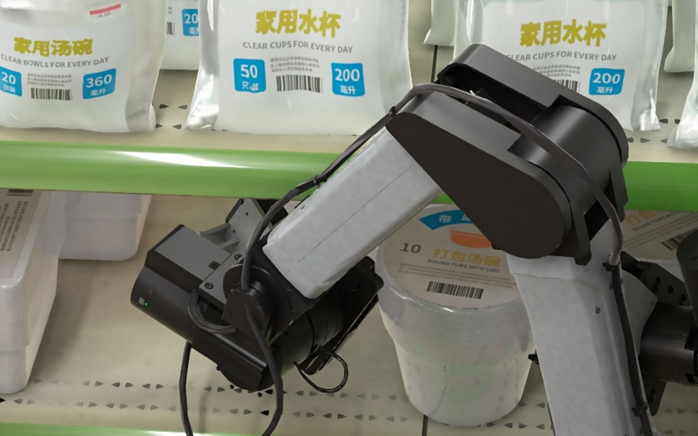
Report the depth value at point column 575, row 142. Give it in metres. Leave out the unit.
1.2
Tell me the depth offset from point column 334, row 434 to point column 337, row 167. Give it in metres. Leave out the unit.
-0.3
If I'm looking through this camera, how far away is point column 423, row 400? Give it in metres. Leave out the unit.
1.5
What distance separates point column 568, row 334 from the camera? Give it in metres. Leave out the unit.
1.2
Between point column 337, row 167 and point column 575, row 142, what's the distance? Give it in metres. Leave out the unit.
0.2
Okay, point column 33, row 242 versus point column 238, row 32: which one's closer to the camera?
point column 238, row 32
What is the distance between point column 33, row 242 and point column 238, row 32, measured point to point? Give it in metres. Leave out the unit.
0.3
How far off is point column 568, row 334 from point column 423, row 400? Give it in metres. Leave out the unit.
0.3
